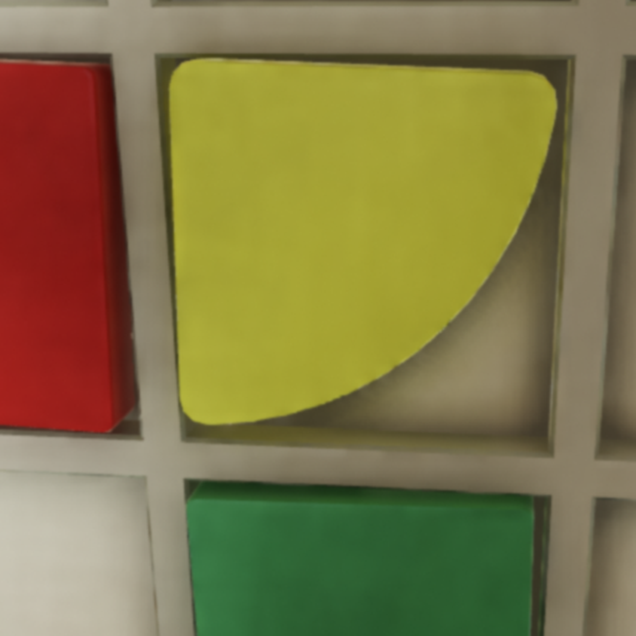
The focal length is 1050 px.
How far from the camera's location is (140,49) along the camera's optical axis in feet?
0.231

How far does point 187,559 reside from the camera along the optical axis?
0.260 ft

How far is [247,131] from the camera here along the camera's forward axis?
69mm

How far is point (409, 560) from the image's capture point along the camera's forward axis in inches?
2.91

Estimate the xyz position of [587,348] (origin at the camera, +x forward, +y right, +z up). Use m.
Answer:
(0.070, 0.018, -0.002)

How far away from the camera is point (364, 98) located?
0.067 meters

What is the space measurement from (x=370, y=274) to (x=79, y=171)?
0.020 metres

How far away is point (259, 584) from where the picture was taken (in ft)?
0.252

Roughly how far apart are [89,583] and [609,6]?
5.8cm

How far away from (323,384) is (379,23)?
24 millimetres

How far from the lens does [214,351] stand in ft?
0.239

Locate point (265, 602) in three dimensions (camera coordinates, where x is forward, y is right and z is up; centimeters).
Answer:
(7.7, -0.4, -2.1)

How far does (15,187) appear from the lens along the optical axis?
0.072m

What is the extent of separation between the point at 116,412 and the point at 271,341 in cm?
1.3
